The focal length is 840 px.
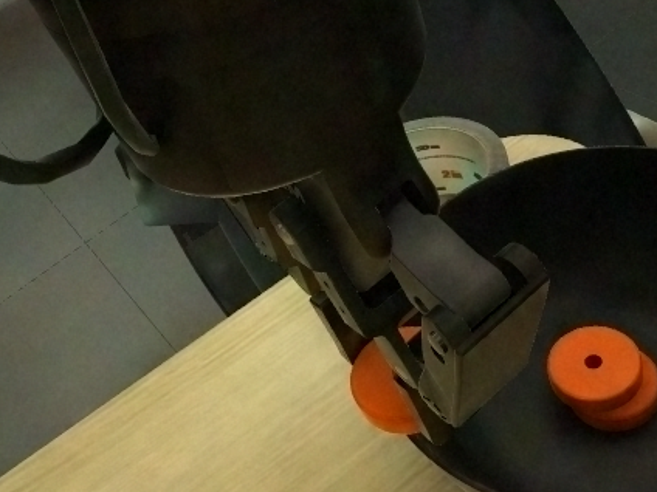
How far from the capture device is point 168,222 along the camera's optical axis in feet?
2.445

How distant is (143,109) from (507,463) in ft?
0.790

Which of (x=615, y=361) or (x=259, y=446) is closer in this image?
(x=615, y=361)

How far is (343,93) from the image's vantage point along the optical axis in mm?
161

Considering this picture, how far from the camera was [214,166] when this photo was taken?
167mm

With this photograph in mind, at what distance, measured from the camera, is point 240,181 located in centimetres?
16.9

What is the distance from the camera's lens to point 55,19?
153 mm

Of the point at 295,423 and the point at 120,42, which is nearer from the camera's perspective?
the point at 120,42

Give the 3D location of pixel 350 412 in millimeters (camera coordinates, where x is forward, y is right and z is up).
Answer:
(391, 10, -77)

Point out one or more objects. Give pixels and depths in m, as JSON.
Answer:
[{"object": "orange ring", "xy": [608, 376], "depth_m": 0.333}]

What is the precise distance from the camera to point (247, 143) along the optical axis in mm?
162

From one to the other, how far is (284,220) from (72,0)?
0.280 ft

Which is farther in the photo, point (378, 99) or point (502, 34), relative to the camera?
point (502, 34)

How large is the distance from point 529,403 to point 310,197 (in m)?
0.208

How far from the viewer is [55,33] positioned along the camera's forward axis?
0.520 feet

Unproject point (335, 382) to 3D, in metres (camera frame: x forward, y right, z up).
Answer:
(0.405, 0.003, -0.066)

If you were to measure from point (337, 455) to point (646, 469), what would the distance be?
0.131 metres

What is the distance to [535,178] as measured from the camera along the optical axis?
375mm
